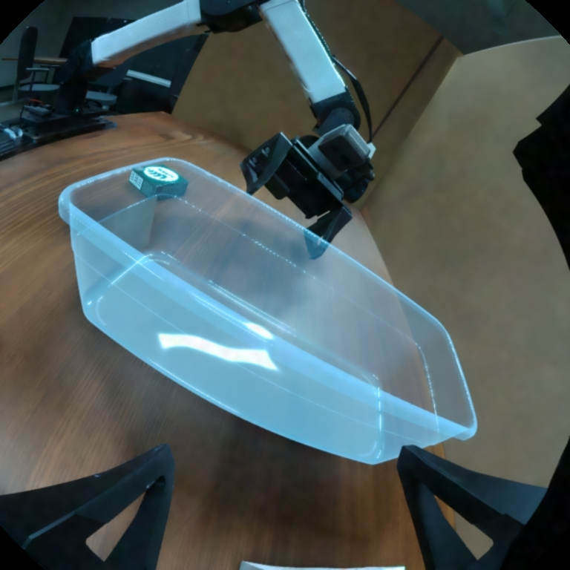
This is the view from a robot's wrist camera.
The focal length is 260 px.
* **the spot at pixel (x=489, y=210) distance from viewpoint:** 320 millimeters.
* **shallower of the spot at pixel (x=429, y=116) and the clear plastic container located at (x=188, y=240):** The clear plastic container located at (x=188, y=240).
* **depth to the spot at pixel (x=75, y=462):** 87 millimeters.
